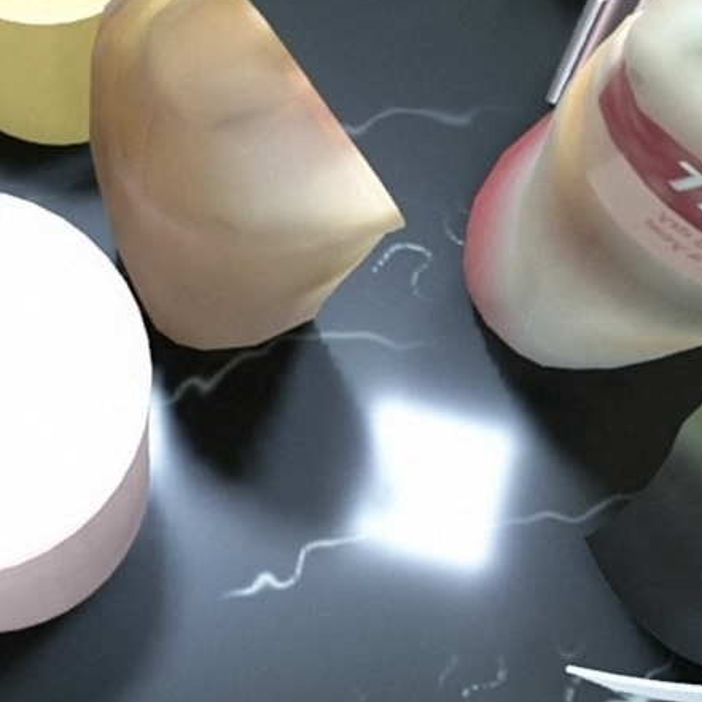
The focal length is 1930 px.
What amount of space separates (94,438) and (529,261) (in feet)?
0.488

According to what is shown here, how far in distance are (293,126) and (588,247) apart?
0.348 feet

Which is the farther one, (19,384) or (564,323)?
(564,323)

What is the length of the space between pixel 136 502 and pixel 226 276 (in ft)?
0.309

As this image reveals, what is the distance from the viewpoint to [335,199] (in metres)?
0.492

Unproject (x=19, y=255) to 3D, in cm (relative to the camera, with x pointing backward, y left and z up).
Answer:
(-54.1, 9.3, 2.7)

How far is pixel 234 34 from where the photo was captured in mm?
470

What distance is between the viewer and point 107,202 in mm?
572

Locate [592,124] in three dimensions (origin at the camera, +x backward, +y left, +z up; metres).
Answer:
(-0.506, -0.063, 0.059)

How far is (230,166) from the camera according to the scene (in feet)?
1.605

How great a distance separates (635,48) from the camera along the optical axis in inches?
17.80

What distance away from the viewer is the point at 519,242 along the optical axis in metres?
0.601

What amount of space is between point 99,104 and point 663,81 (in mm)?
160

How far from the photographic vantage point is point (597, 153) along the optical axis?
1.667 feet

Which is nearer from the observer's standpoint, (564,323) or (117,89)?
(117,89)

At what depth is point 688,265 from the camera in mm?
511

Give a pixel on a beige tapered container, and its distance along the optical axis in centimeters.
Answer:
[220, 218], 50.4 centimeters
